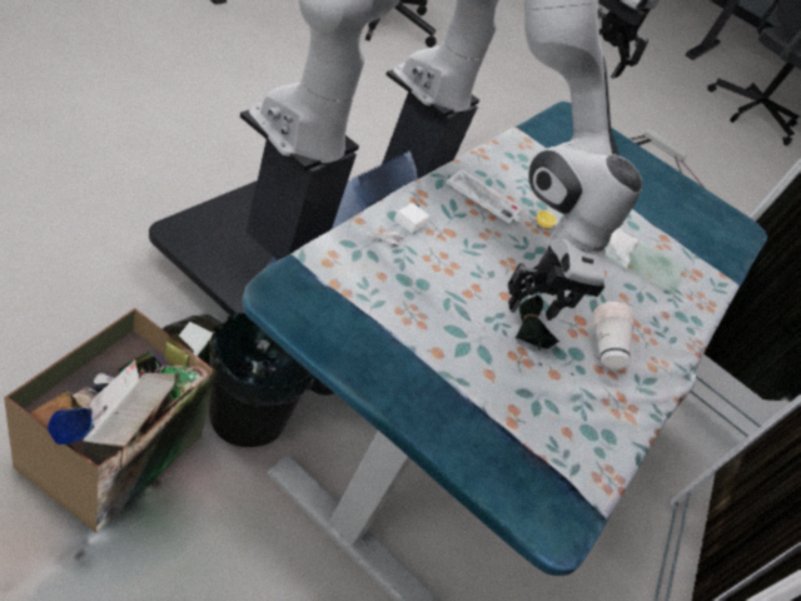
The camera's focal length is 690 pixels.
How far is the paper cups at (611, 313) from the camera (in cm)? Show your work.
Actual size ≈ 7.1 cm
Endpoints: (594, 314), (633, 313)
Apparent size = √((633 − 594)² + (314 − 313)²) = 39 px
Depth = focal length × actual size ÷ apparent size = 690 × 7.1 ÷ 39 = 125.6 cm
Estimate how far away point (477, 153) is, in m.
1.696
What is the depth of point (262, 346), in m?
1.667
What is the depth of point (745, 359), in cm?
219.7
